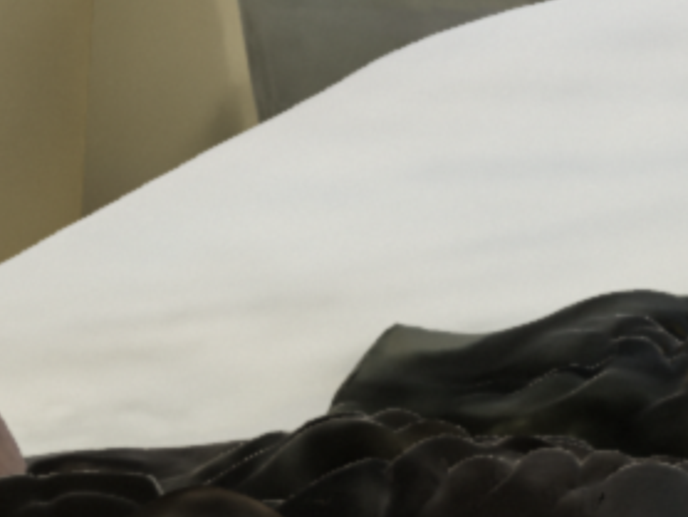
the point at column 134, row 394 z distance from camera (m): 2.58
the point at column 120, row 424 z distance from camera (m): 2.55
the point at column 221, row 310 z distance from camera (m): 2.69
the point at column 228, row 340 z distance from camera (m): 2.65
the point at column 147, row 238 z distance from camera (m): 2.79
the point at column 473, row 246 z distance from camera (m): 2.78
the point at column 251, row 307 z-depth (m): 2.69
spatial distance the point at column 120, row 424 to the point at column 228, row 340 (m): 0.13
